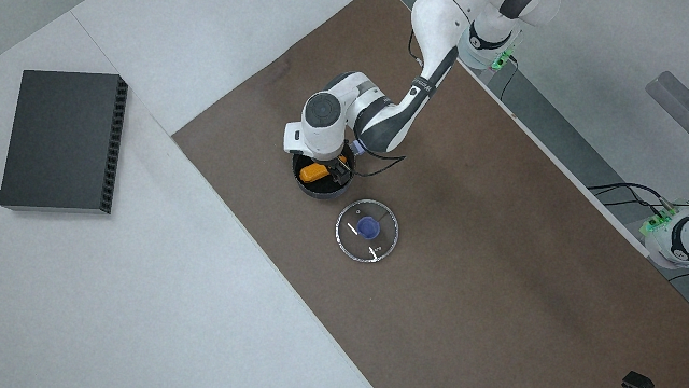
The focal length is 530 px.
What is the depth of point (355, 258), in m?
1.441
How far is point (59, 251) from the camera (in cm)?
143.0
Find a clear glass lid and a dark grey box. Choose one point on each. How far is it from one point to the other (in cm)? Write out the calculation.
Clear glass lid: at (362, 237), depth ≈ 144.0 cm
Dark grey box: at (71, 178), depth ≈ 140.1 cm
Difference in the image plane ≈ 77.9 cm
Depth difference = 144.0 - 140.1 = 3.9 cm
Straight-line distance = √(difference in the image plane² + depth difference²) = √(77.9² + 3.9²) = 78.0 cm
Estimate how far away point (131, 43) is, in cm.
157.6
